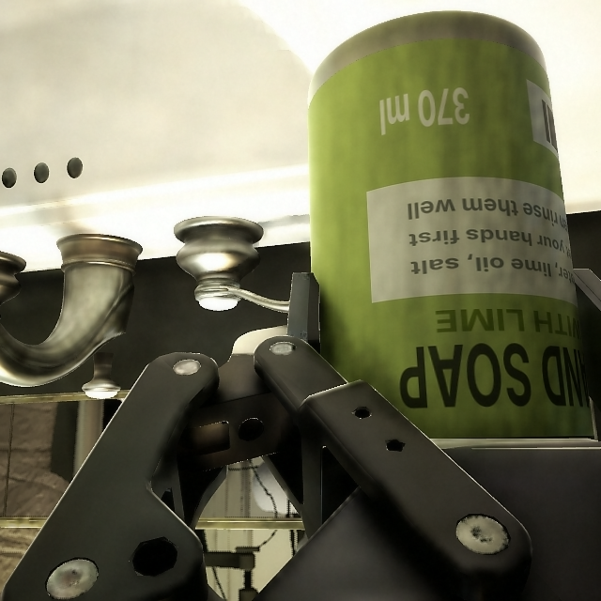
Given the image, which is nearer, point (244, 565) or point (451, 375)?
point (451, 375)

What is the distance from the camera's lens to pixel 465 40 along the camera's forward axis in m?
0.144

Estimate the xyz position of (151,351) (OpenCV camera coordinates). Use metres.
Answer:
(-0.121, 0.042, 0.497)

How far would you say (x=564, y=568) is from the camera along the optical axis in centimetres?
7.6

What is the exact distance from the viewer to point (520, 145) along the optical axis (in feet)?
0.463

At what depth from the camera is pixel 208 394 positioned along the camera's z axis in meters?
0.114

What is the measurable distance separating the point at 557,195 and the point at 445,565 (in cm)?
10.4

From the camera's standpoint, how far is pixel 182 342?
1.614 ft

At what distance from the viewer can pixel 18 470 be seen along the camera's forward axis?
0.485 meters

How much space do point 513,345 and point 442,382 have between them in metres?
0.017

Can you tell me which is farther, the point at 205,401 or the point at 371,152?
the point at 371,152

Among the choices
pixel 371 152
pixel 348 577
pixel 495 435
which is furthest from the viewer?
pixel 371 152

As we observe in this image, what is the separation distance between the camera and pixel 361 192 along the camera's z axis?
144mm

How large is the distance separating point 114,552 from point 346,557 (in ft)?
0.097

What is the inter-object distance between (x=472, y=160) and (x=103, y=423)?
0.409 metres

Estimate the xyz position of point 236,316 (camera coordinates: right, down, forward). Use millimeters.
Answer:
(-51, 13, 485)

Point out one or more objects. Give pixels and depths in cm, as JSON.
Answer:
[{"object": "faucet handle", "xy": [213, 294], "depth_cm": 41.7}, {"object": "white-capped metal knob", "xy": [101, 372], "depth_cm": 45.4}]

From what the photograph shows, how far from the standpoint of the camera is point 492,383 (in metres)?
0.125
